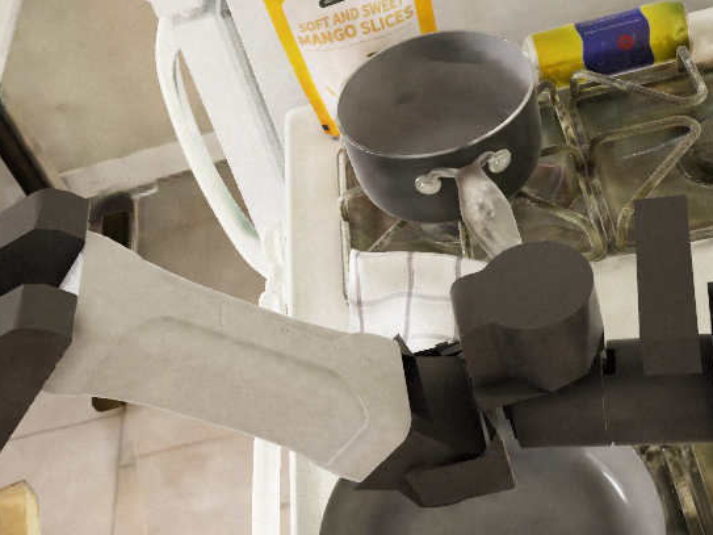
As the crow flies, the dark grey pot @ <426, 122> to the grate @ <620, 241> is 219 mm.
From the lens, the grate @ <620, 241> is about 838 mm away.
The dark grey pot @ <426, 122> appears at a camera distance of 957 mm.
